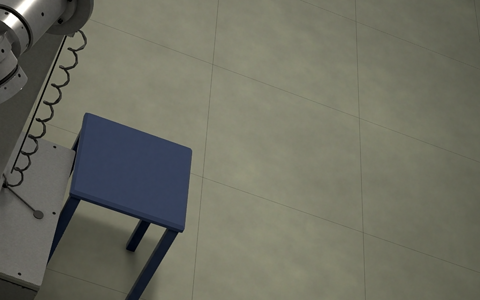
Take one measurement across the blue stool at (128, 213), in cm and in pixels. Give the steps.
Physical span ~ 32.8 cm
Opposite edges: (68, 192), (182, 232)
Span in the image = sqrt((182 - 68)**2 + (232 - 192)**2) = 121 px
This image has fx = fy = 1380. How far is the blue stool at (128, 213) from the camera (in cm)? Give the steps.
Depth = focal length * physical span / span in the image = 1380 * 32.8 / 121 = 374.1 cm
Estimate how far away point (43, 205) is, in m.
3.660
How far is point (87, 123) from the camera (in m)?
3.883
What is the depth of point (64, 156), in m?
3.816
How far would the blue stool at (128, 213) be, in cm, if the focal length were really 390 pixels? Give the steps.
Depth = focal length * physical span / span in the image = 390 * 32.8 / 121 = 105.7 cm
